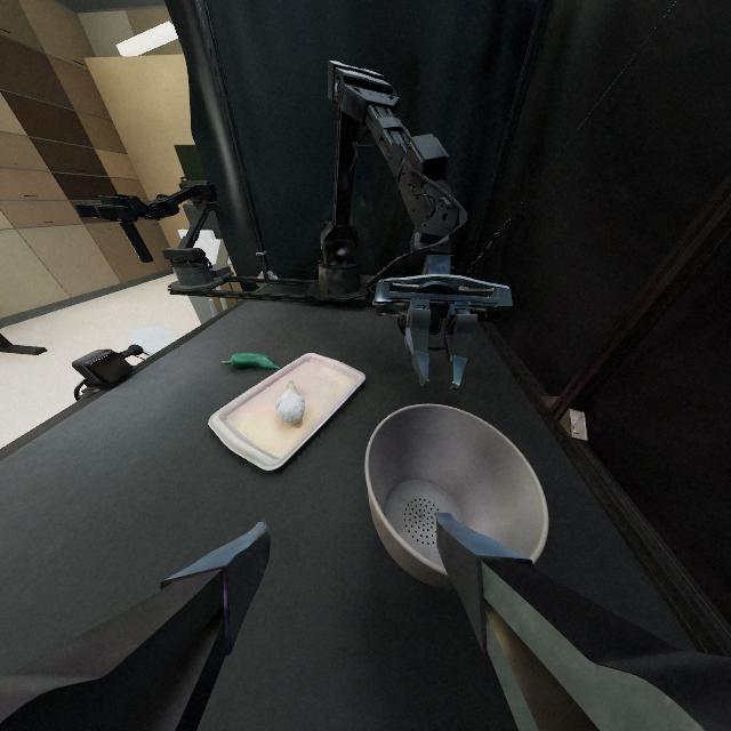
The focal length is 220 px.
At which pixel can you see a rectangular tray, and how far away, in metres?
(254, 412), 0.340 metres

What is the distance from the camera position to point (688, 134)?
0.746 feet

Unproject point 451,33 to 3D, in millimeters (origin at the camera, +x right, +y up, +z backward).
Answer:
(194, 748, -494)

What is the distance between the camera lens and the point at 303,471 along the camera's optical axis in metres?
0.27

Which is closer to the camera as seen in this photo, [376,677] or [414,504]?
[376,677]

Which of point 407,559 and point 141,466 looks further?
point 141,466

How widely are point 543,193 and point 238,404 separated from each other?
698 mm

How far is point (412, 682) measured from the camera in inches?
5.99

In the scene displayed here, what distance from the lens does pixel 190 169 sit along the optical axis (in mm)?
1068

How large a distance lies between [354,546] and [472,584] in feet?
0.60

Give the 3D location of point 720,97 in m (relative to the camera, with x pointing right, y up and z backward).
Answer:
(0.331, 0.250, -0.204)

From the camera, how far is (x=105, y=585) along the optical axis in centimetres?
18.7

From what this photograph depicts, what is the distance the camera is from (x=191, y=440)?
0.987 ft

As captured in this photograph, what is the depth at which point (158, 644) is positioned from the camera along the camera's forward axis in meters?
0.04

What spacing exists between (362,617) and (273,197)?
1.01 metres

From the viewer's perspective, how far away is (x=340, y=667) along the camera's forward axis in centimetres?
15.6

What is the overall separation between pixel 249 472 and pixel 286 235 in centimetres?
84.1

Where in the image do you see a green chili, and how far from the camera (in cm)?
(256, 358), 42.4 cm

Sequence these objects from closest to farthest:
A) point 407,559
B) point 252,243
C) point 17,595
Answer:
point 407,559
point 17,595
point 252,243
